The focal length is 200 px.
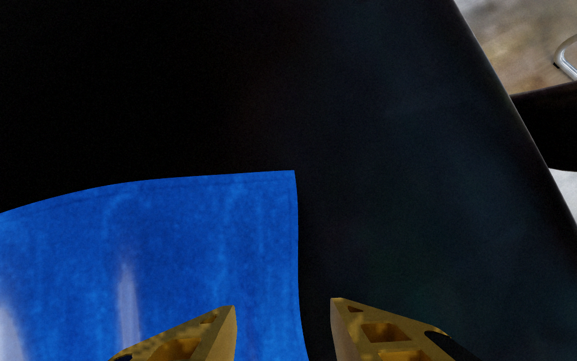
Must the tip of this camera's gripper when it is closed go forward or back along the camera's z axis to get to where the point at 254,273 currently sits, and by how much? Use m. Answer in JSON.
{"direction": "forward", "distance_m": 0.024}

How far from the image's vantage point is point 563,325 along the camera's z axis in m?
0.114

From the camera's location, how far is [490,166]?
12.2 cm

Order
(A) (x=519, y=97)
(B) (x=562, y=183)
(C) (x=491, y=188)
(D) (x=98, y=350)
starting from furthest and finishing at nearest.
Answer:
(B) (x=562, y=183), (A) (x=519, y=97), (C) (x=491, y=188), (D) (x=98, y=350)

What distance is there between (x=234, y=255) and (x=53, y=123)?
0.127 m

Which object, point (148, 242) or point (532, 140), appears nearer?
point (148, 242)

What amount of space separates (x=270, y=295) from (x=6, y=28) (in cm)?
22.1

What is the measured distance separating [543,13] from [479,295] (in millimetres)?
1465

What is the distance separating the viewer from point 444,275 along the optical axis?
0.376ft

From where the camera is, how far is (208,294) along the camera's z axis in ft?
0.345

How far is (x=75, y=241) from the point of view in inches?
4.13

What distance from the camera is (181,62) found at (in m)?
0.125

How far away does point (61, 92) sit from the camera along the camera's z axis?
118 mm

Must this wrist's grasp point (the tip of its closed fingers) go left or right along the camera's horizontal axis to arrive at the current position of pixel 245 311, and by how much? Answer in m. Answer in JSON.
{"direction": "left", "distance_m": 0.020}

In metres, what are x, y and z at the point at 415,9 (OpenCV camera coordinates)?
(0.085, -0.114, 0.136)

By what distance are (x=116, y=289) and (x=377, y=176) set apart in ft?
0.498

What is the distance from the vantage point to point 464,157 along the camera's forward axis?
123mm

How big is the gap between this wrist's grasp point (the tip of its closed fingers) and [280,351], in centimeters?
3.9

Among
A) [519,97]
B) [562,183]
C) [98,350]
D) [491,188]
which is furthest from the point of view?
[562,183]

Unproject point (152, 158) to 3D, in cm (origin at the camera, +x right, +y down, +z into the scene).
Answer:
(-7.7, -1.3, 11.6)

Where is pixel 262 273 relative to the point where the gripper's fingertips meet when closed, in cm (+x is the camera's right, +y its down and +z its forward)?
(-1.1, -0.4, 2.4)

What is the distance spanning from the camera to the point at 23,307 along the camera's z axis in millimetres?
97

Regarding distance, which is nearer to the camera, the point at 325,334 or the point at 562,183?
the point at 325,334

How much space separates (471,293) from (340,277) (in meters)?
0.075

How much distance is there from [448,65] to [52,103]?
0.789 ft

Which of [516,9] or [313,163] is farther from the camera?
[516,9]

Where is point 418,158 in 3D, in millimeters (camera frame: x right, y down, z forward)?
(78, -13, 122)
